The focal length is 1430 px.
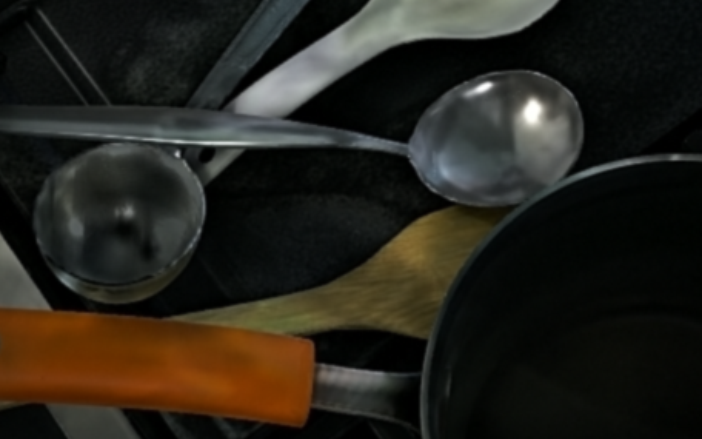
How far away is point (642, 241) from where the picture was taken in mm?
527

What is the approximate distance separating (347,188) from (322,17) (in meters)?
0.08

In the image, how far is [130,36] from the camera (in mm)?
643

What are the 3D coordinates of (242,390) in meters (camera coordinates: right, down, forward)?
(-0.033, 0.052, 0.437)

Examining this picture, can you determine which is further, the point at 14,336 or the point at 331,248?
the point at 331,248

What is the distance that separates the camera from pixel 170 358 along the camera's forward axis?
433 millimetres

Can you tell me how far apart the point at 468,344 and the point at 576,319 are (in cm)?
8.2

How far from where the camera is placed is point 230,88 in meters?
0.60

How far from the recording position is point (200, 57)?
637mm

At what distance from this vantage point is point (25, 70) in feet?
2.12

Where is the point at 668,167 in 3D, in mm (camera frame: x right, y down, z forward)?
(107, -18, 481)

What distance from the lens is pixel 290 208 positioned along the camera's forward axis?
60.7cm

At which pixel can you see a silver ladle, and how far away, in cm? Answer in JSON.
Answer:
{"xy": [496, 119], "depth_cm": 61.2}

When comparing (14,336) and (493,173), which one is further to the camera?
(493,173)

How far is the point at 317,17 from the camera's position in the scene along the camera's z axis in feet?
2.10

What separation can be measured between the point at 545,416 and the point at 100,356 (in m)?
0.20

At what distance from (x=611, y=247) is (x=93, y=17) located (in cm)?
26.5

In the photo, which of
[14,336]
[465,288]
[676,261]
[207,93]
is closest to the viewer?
[14,336]
